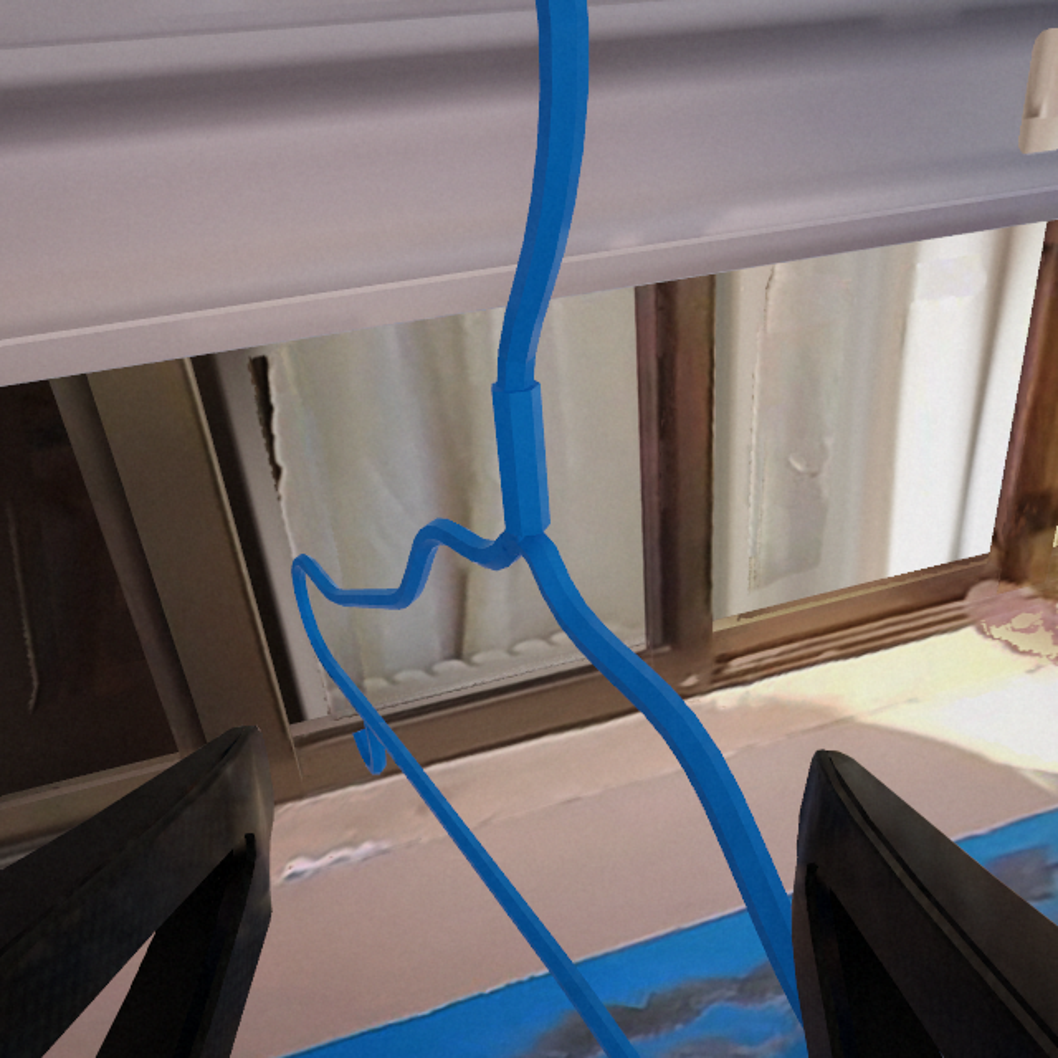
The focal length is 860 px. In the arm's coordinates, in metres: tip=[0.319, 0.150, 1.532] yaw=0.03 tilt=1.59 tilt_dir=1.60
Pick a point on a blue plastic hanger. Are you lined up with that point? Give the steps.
Blue plastic hanger: pixel (551, 161)
Spot straight below the gripper: below the picture
Error right in the picture ≈ 0.007 m
Error up in the picture ≈ 0.038 m
Picture right, in the arm's axes = (cos(yaw), sin(yaw)) = (cos(0.03), sin(0.03)) = (1.000, 0.030)
Picture up, in the arm's axes = (-sin(yaw), cos(yaw)) = (-0.030, 1.000)
Move = error right · picture right + error up · picture up = 0.007 · (1.000, 0.030) + 0.038 · (-0.030, 1.000) = (0.006, 0.038) m
Goal = tip + move = (0.319, 0.150) + (0.006, 0.038) = (0.325, 0.188) m
Distance to move = √(0.006² + 0.038²) = 0.038 m
Lined up (within 0.02 m)? 0.038 ≥ 0.02, so no
